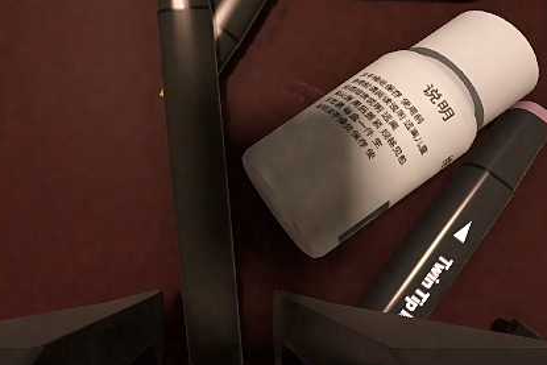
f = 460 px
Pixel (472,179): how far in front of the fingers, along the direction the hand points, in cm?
1.6 cm
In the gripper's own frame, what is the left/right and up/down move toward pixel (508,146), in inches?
3.2 in right, 1.6 in up
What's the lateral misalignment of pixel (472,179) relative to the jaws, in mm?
72 mm right
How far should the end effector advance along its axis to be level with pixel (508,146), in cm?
1.8 cm
